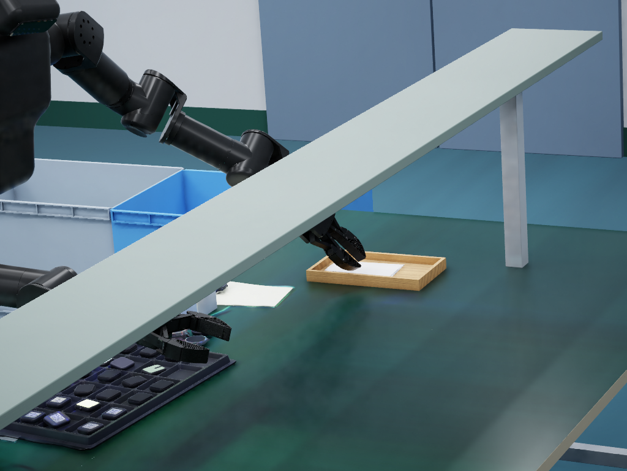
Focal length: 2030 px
Input: Which lies at the greater depth: the spot at pixel x=300, y=467 or the wooden tray @ x=437, y=270? Reply in plain English.
Output: That's the wooden tray @ x=437, y=270.
Input: Say how far the wooden tray @ x=437, y=270 is from the white sheet @ x=250, y=294. Give it in m. Reply in plain English.
Output: Roughly 0.42 m in a straight line.
Input: Is the spot at pixel x=148, y=310 more distant from the camera than 2 m? True or false?
Output: True
Input: I'd like the distance from the camera to the white sheet @ x=250, y=294. Give it in m. Reply in plain English.
Output: Estimated at 4.45 m.
Input: Please estimate how far the spot at pixel x=148, y=310 lies from the spot at pixel x=242, y=249. Give it in m. Reply in plain English.
Output: Somewhere around 0.29 m.
Input: So is the spot at pixel x=476, y=340 further from the camera than 2 m, would you say? True or false?
Output: True
